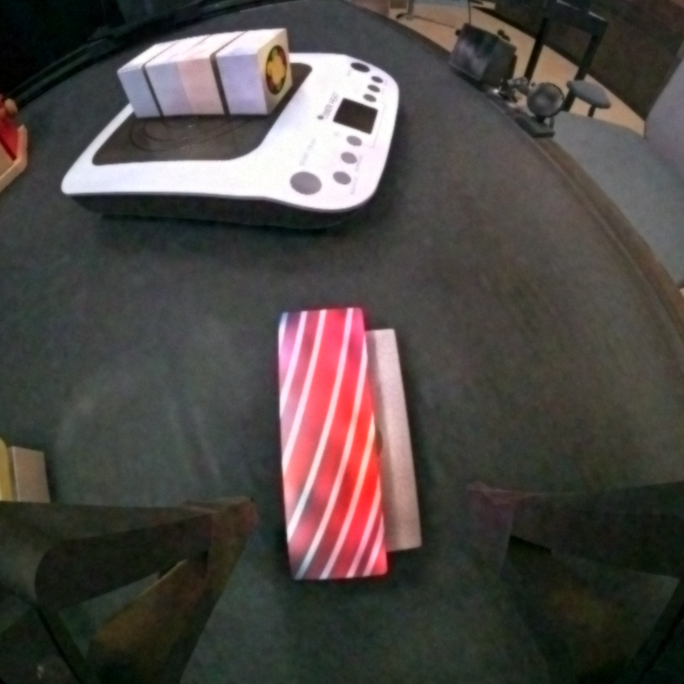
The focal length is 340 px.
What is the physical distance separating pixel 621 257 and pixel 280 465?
0.22 meters

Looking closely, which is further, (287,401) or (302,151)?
(302,151)

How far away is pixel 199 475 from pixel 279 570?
0.154 ft

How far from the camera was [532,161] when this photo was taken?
181 millimetres

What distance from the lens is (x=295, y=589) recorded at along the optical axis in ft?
0.33

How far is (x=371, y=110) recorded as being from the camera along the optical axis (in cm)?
15.4

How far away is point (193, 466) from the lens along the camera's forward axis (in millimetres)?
117

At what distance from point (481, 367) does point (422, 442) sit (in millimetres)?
40

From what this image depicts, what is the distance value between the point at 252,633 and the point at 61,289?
198mm

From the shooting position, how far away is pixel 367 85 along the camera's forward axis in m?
0.16

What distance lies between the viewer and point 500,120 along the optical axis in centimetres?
19.8

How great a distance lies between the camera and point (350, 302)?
0.14 m

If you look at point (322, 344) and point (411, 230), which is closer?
point (322, 344)

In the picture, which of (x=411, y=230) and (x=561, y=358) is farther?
(x=411, y=230)

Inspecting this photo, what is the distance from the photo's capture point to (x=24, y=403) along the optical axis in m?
0.12

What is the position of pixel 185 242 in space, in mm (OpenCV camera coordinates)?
(-80, -50, 155)

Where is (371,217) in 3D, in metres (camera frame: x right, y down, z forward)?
(0.014, -0.061, 0.159)
